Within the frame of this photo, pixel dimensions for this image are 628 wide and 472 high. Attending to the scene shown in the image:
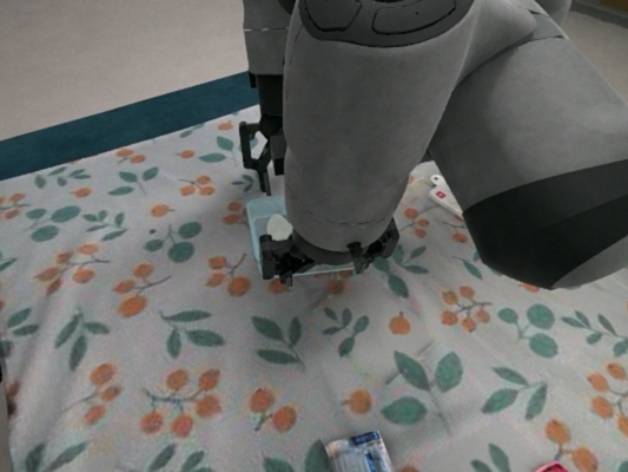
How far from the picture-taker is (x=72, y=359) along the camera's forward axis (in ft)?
1.34

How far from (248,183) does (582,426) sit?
0.53 m

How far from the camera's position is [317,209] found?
23.8cm

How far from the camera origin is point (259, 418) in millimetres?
369

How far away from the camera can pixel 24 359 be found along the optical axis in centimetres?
40.7

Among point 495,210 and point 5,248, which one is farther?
point 5,248

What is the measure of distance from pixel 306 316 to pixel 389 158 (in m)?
0.30

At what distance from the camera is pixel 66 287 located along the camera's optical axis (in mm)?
464

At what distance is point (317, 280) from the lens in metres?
0.48

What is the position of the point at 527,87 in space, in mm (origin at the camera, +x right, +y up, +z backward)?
(103, 71, -174)

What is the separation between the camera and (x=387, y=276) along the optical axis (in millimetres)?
481

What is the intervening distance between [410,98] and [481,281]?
0.39 m

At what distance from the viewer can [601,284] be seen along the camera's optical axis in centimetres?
47.4

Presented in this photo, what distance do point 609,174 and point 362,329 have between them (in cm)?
32.1

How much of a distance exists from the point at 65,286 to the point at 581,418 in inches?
23.59

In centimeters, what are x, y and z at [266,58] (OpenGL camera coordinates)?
(-5.4, 20.4, -42.7)

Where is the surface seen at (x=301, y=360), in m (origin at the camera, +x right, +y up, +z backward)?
(-0.014, -0.137, -0.408)

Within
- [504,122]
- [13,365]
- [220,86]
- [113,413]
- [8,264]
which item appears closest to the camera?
[504,122]

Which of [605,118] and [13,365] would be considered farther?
[13,365]

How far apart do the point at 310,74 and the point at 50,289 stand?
1.521 feet

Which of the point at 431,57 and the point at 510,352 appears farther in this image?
the point at 510,352

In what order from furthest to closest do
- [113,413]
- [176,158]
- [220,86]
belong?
[220,86] > [176,158] > [113,413]

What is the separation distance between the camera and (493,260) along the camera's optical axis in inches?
7.56
